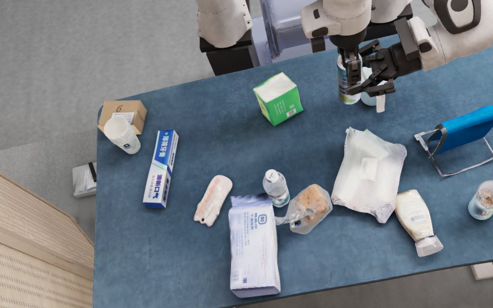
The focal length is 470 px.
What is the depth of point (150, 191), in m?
1.315
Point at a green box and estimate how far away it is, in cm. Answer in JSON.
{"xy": [284, 103], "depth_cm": 130.7}
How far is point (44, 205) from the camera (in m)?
1.932
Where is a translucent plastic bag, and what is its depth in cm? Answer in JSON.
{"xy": [368, 188], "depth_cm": 119.0}
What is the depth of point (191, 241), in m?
1.272
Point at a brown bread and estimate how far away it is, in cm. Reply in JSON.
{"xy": [299, 220], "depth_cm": 115.0}
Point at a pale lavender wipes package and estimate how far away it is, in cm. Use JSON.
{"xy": [256, 266], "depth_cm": 110.0}
